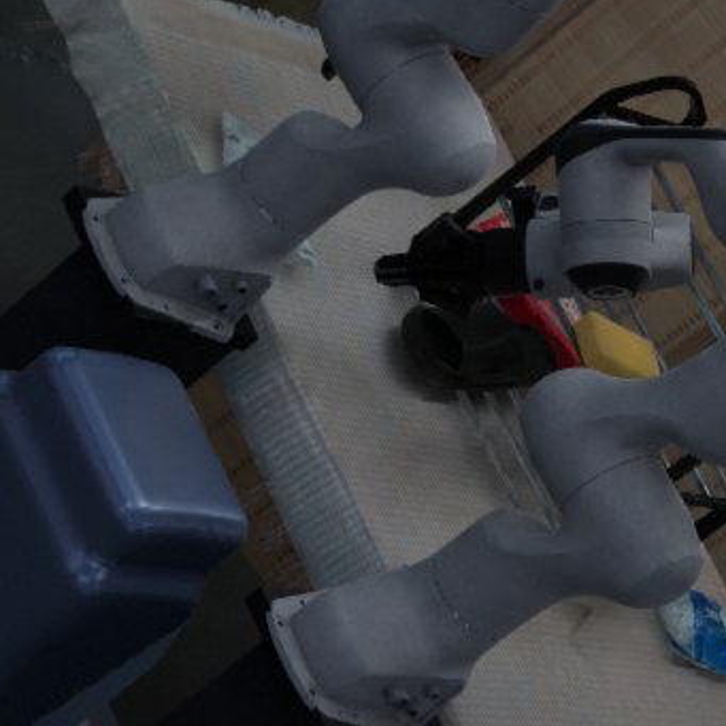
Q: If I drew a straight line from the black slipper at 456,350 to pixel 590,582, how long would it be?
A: 2.4 ft.
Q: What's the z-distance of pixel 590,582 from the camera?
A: 12.5 ft.
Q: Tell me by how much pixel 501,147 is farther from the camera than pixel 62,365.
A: 3.6 ft.
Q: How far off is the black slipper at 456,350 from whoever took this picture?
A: 14.8 ft.
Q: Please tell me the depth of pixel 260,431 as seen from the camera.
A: 14.1 ft.
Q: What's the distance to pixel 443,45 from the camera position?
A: 13.3 ft.
